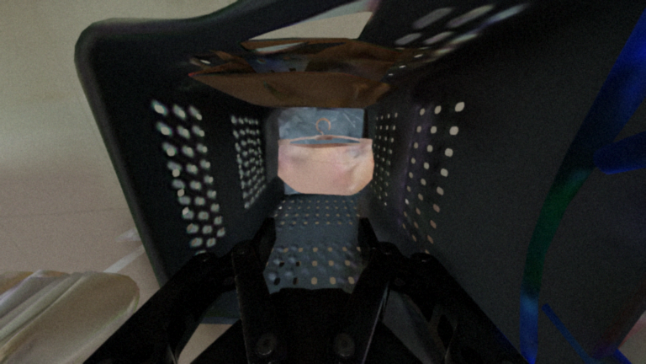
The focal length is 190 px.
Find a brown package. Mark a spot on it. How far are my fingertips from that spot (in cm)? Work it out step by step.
Where the fingertips would meet: pixel (316, 224), depth ≈ 16.0 cm
Brown package: pixel (349, 65), depth ≈ 24.2 cm
Ahead = object depth − fingertip depth = 24.2 − 16.0 = 8.2 cm
Right of the fingertips ≈ 4.0 cm
Down from the fingertips ≈ -18.7 cm
Straight-line distance = √(ahead² + right² + down²) = √(8.2² + 4.0² + (-18.7)²) = 20.8 cm
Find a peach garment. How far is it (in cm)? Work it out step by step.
Location: (299, 172)
Opposite edges: (278, 156), (373, 156)
Size in the image = 373 − 278 = 95 px
Real size ≈ 29.3 cm
Depth = focal length × real size / size in the image = 190 × 29.3 / 95 = 58.6 cm
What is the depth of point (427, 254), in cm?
10.4
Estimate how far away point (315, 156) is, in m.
0.56
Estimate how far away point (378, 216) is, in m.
0.53
